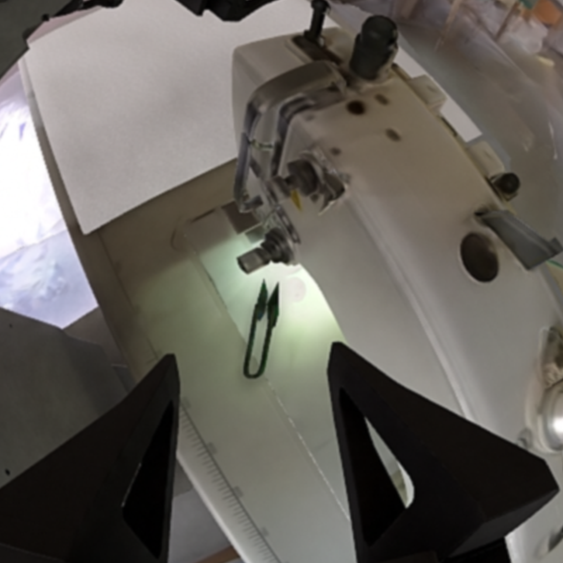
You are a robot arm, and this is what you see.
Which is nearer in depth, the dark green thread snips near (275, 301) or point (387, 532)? Point (387, 532)
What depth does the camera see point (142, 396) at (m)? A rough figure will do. 0.08 metres
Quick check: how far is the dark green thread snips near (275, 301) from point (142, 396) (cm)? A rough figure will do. 27 centimetres
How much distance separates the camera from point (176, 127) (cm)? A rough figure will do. 38 centimetres
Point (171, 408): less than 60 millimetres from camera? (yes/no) No
